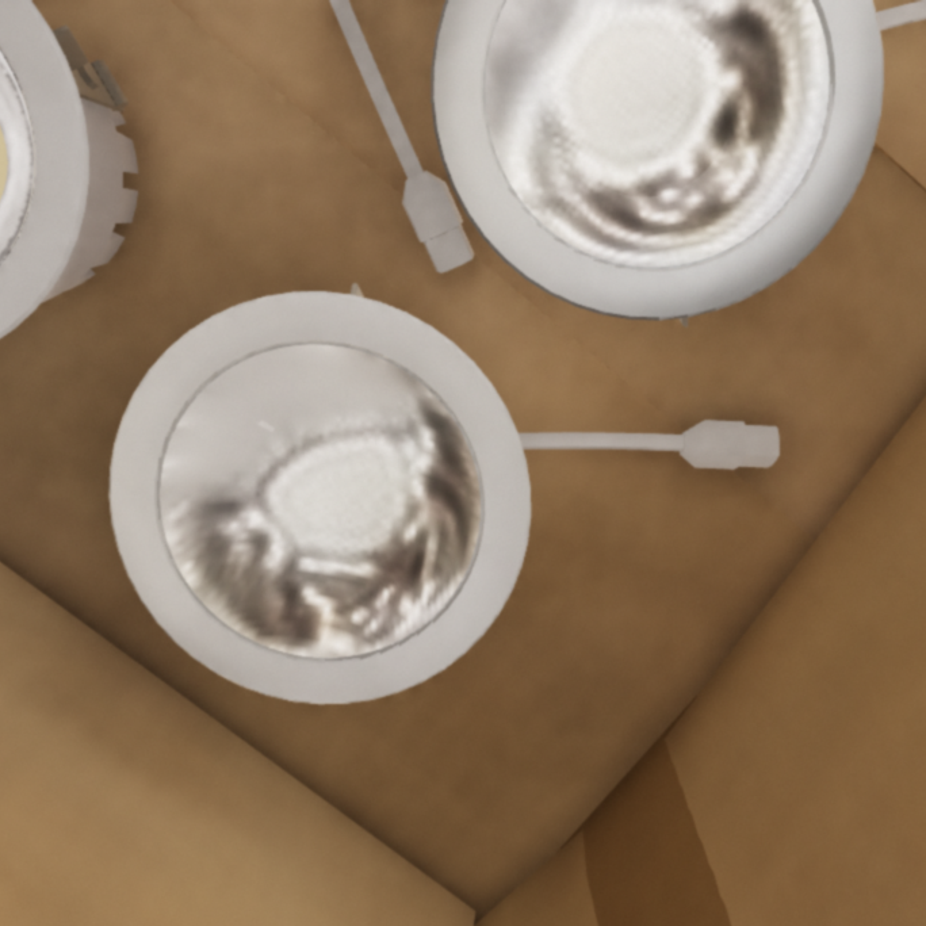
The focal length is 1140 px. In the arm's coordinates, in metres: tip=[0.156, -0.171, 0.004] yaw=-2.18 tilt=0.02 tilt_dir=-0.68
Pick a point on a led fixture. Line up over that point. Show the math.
Led fixture: at (302, 534)
Going straight down, the gripper lands at: (487, 489)
Error right in the image ~ -0.033 m
Error up in the image ~ -0.011 m
Image right, in the arm's axes = (cos(yaw), sin(yaw)) = (cos(-2.18), sin(-2.18)) = (-0.572, -0.820)
Image up, in the arm's axes = (-sin(yaw), cos(yaw)) = (0.820, -0.572)
Move = error right * image right + error up * image up = -0.033 * (-0.572, -0.820) + (-0.011) * (0.820, -0.572) = (0.010, 0.033) m
Goal = tip + move = (0.156, -0.171) + (0.010, 0.033) = (0.166, -0.138) m
Distance to move = sqrt(0.010**2 + 0.033**2) = 0.034 m
Lined up already (within 0.02 m)? 0.034 >= 0.02, so no
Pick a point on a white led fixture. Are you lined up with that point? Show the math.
White led fixture: at (451, 245)
Going straight down, the gripper lands at: (487, 489)
Error right in the image ~ -0.008 m
Error up in the image ~ 0.038 m
Image right, in the arm's axes = (cos(yaw), sin(yaw)) = (cos(-2.18), sin(-2.18)) = (-0.572, -0.820)
Image up, in the arm's axes = (-sin(yaw), cos(yaw)) = (0.820, -0.572)
Move = error right * image right + error up * image up = -0.008 * (-0.572, -0.820) + 0.038 * (0.820, -0.572) = (0.036, -0.015) m
Goal = tip + move = (0.156, -0.171) + (0.036, -0.015) = (0.192, -0.186) m
Distance to move = sqrt(0.036**2 + (-0.015)**2) = 0.039 m
Lined up (within 0.02 m)? 0.039 >= 0.02, so no
